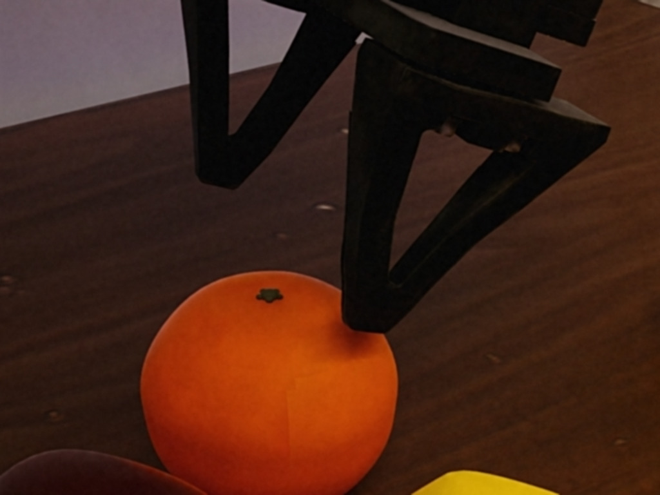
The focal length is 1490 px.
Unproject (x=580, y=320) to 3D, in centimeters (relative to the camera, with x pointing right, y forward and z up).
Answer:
(9.0, 53.7, -2.6)

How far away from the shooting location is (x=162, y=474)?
1.117 feet

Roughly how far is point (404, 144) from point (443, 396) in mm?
156

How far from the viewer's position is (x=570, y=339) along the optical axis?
524 millimetres

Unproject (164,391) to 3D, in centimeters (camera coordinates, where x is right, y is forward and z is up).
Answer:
(-4.6, 40.9, -4.0)

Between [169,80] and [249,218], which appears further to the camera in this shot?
[169,80]

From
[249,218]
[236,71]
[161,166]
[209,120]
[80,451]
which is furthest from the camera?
[236,71]

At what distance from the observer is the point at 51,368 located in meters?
0.505

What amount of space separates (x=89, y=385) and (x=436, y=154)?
0.779ft

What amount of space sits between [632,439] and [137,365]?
0.167 meters

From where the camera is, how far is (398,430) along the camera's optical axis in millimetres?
472

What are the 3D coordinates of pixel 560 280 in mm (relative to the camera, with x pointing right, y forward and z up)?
(87, 564, -12)

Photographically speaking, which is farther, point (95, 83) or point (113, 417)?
point (95, 83)

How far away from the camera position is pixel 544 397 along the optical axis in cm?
49.0

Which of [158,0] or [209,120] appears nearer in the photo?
[209,120]

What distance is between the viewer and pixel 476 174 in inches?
15.27

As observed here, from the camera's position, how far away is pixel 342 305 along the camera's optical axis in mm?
389

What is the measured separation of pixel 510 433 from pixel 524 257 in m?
0.125

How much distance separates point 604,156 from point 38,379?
29.5cm

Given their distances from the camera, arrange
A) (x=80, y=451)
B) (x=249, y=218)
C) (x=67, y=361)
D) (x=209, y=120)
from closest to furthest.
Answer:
(x=80, y=451)
(x=209, y=120)
(x=67, y=361)
(x=249, y=218)

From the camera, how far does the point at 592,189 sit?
64.0 cm

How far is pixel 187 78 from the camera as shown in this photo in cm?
79.4

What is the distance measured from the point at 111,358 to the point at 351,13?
0.196m
